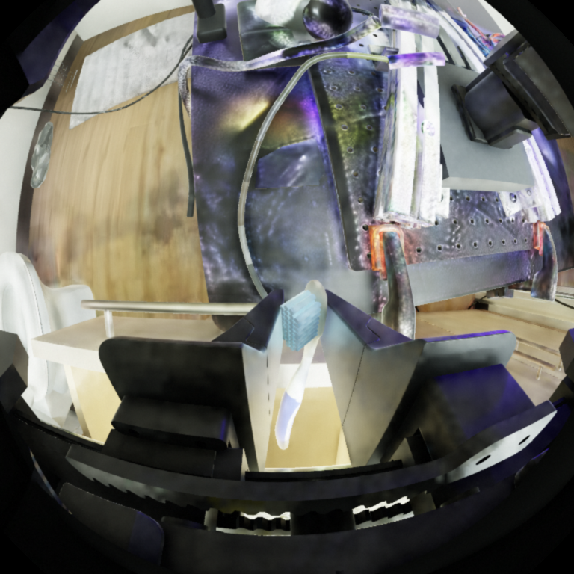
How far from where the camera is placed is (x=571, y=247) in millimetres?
244

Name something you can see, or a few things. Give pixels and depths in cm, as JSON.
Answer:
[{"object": "toothbrush", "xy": [307, 313], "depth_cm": 8.4}]

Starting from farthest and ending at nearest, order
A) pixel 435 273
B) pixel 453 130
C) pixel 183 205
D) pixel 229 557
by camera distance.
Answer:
pixel 183 205
pixel 435 273
pixel 453 130
pixel 229 557

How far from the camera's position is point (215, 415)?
0.042 meters

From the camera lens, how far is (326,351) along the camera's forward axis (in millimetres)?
94

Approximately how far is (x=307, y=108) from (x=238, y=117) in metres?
0.070

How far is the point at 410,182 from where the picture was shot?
171mm

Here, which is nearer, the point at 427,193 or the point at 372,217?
the point at 427,193

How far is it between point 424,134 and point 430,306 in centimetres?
98.6

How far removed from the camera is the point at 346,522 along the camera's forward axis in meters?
0.030

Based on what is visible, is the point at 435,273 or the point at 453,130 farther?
the point at 435,273

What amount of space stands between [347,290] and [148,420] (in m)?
0.214

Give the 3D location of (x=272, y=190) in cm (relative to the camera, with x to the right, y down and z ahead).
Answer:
(-1.3, -8.7, 22.4)

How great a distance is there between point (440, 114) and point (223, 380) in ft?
0.852

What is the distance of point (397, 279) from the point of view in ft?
0.642

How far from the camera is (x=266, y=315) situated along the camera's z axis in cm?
8.0

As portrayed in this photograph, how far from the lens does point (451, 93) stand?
165 mm

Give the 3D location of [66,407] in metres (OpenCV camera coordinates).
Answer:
(-0.882, 0.482, 0.682)
